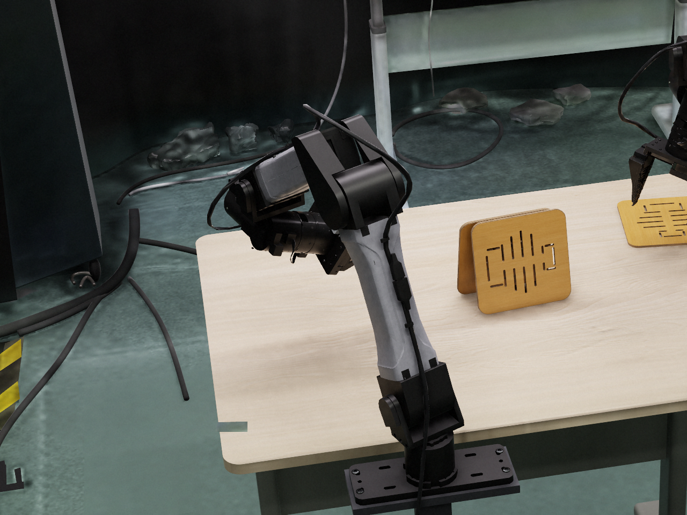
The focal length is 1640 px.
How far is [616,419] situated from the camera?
7.094 ft

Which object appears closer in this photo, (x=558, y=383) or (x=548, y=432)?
(x=558, y=383)

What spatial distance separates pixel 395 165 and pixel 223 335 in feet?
1.991

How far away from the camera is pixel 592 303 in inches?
93.49

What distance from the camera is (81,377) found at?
3.511m

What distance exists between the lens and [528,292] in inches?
93.31

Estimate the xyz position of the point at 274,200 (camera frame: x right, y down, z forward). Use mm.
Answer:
(-90, -74, 2133)

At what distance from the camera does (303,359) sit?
2.307 meters

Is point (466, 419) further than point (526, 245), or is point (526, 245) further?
point (526, 245)

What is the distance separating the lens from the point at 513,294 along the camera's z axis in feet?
7.763

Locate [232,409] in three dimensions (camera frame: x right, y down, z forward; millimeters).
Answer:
(-150, 206, 2219)

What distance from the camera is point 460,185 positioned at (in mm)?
4101

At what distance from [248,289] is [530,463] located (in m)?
0.581

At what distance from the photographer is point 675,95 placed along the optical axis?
7.926 ft

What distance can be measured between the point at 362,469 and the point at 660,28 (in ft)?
7.315

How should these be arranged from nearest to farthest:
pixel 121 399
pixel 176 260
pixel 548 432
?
1. pixel 548 432
2. pixel 121 399
3. pixel 176 260

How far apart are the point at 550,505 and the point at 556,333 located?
0.792 m
